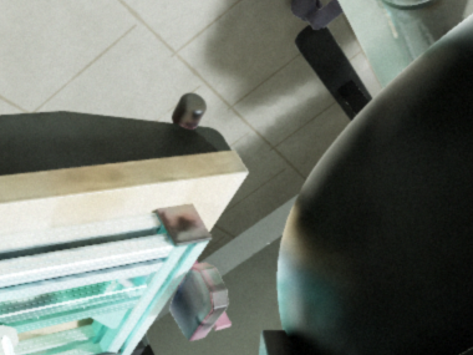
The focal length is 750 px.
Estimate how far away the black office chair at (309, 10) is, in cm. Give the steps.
Physical span ≈ 11.0 cm
Opposite edges: (290, 7), (339, 15)
Span in the image = √((339 - 290)² + (15 - 7)²) = 50 px
Depth = focal length · physical span / span in the image = 750 · 11.0 / 50 = 165.0 cm
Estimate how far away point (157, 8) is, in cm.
149.0
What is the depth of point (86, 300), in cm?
63.7
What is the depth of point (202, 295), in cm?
66.7
